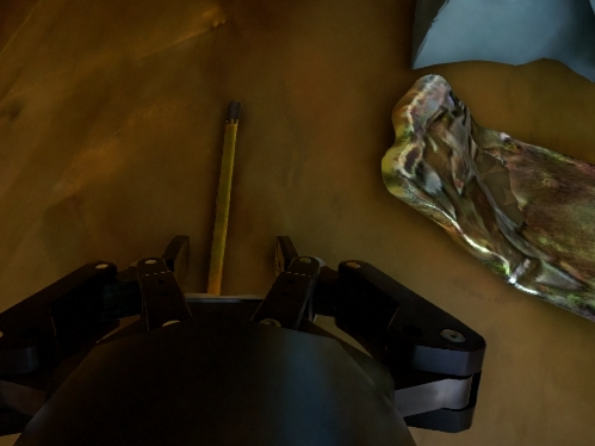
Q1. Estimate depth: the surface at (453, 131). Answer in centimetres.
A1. roughly 21.2cm

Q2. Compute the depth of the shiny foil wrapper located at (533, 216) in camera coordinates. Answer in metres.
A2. roughly 0.220m

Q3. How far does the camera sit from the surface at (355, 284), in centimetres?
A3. roughly 13.3cm

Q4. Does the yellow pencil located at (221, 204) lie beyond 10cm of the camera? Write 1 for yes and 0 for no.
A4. 1

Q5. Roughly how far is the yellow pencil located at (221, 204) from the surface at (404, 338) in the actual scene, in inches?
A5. roughly 4.8in

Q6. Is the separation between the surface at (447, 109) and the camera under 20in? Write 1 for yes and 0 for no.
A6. 1

